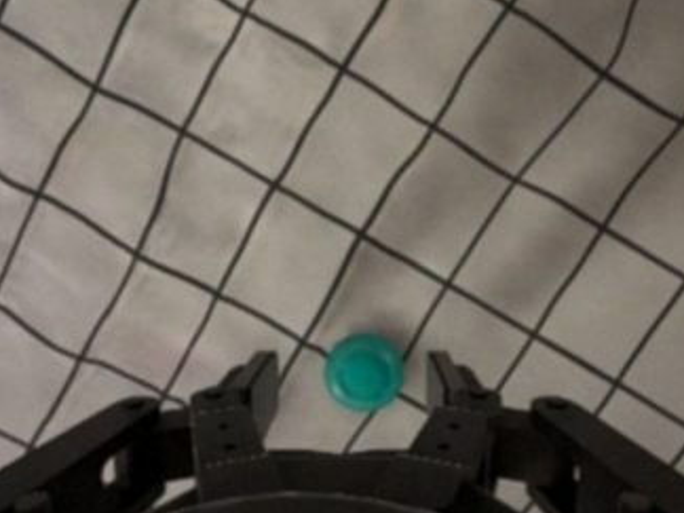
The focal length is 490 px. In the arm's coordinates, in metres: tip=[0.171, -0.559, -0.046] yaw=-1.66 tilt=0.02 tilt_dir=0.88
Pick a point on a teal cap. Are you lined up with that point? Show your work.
Teal cap: pixel (364, 357)
Where the gripper would land: (353, 370)
Offset right in the image ≈ 0.004 m
Offset up in the image ≈ 0.005 m
Image right, in the arm's axes = (cos(yaw), sin(yaw)) = (cos(-1.66), sin(-1.66)) = (-0.089, -0.996)
Image up, in the arm's axes = (-sin(yaw), cos(yaw)) = (0.996, -0.089)
Move = offset right * image right + offset up * image up = 0.004 * (-0.089, -0.996) + 0.005 * (0.996, -0.089) = (0.005, -0.004) m
New position = tip + move = (0.171, -0.559) + (0.005, -0.004) = (0.176, -0.563) m
Distance to move = sqrt(0.005^2 + (-0.004)^2) = 0.006 m
Lined up (within 0.02 m)? 0.006 < 0.02, so yes
